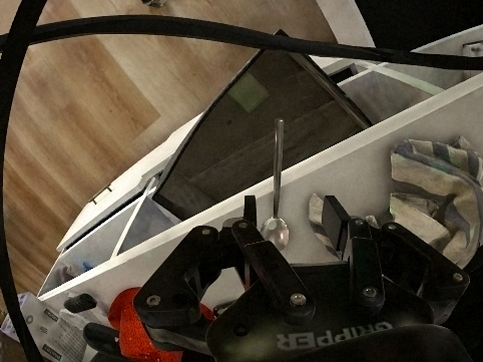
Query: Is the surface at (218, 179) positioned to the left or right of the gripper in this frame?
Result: left
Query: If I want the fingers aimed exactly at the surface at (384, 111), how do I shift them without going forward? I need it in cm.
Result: right: 22.1 cm, up: 5.6 cm
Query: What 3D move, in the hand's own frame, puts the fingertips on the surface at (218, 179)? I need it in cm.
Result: left: 8.8 cm, down: 8.5 cm, forward: 28.4 cm
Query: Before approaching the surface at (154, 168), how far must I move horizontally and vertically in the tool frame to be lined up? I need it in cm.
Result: left: 23.3 cm, down: 7.3 cm
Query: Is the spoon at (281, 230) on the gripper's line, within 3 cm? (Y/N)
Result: N
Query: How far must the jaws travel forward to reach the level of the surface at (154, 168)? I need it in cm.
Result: 32.6 cm
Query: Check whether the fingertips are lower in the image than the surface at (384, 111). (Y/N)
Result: Y
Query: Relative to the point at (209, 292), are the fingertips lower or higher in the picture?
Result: higher
